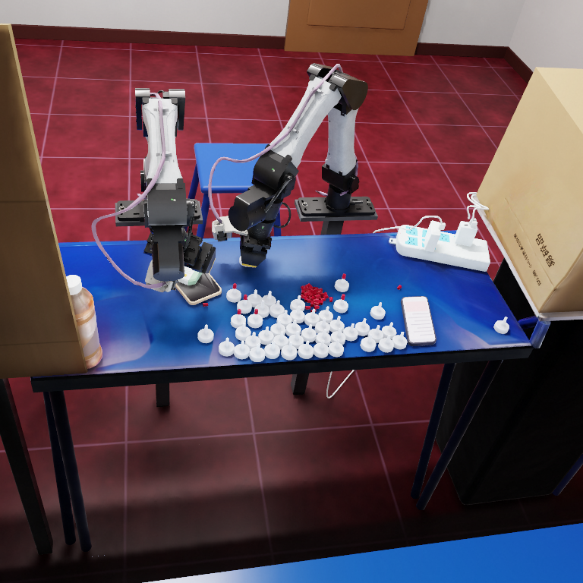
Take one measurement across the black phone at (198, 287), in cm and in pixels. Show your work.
Physical span ≈ 8.5 cm
Edges: (181, 295), (215, 281)
Apparent span = √((215 − 181)² + (295 − 281)²) = 37 px
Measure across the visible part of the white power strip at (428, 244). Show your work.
Physical span ≈ 23.6 cm
Edges: (395, 238), (489, 256)
Apparent span = √((489 − 395)² + (256 − 238)²) = 96 px
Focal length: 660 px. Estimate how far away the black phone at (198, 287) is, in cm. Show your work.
Depth = focal length × physical span / apparent span = 660 × 8.5 / 37 = 151.6 cm
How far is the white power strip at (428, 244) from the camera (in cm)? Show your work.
Depth = focal length × physical span / apparent span = 660 × 23.6 / 96 = 162.3 cm
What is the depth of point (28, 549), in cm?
176.8
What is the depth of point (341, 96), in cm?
140.9
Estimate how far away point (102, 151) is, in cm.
317.9
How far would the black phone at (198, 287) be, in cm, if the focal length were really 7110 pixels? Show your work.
Depth = focal length × physical span / apparent span = 7110 × 8.5 / 37 = 1633.4 cm
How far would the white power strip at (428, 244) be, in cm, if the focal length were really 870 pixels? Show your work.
Depth = focal length × physical span / apparent span = 870 × 23.6 / 96 = 213.9 cm
